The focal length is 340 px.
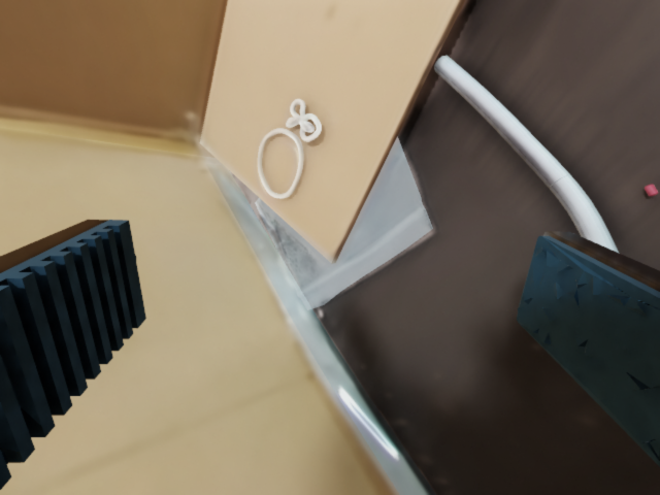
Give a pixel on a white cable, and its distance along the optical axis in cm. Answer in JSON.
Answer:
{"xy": [597, 232], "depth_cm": 11.2}

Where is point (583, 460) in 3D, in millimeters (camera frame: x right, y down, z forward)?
(93, 78, 126)

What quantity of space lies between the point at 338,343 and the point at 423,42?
0.17 m

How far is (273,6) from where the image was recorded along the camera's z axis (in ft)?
0.70

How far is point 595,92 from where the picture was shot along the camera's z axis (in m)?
0.12

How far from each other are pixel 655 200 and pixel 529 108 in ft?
0.17

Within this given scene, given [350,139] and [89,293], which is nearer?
[89,293]

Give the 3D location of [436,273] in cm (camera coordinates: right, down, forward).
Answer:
(5.1, 1.3, 16.5)

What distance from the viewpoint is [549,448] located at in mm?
134

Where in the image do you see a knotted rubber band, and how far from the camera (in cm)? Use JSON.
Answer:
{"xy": [290, 121], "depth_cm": 20.6}

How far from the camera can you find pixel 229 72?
258mm

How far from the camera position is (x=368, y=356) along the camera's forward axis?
20.2cm

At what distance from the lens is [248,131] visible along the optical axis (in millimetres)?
247

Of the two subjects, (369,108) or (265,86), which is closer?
(369,108)

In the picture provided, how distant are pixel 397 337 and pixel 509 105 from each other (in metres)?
0.12

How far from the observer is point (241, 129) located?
25.3 cm

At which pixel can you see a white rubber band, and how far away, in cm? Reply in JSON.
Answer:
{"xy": [265, 184], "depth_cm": 23.1}

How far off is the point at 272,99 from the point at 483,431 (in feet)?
0.72

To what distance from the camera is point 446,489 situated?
0.17 meters

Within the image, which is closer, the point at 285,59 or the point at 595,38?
the point at 595,38
